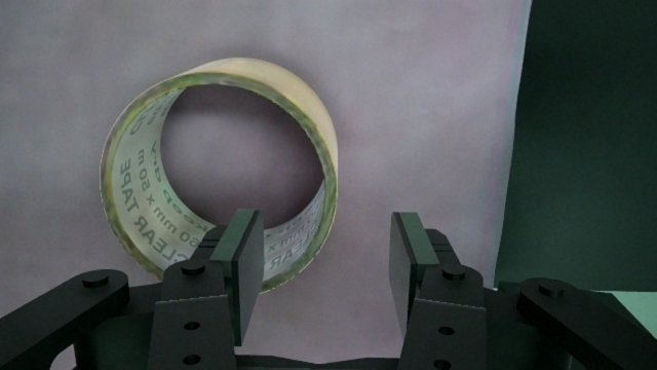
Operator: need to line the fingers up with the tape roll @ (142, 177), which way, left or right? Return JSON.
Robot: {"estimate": "left"}
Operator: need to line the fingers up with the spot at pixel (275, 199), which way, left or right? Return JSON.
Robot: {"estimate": "left"}
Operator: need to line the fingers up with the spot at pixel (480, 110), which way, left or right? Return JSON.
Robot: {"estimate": "right"}
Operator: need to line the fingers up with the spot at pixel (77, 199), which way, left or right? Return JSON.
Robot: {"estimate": "left"}
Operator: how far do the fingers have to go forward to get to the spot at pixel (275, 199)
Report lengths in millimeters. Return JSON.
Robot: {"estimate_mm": 107}
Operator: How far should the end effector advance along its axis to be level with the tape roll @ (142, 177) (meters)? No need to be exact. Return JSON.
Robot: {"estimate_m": 0.08}
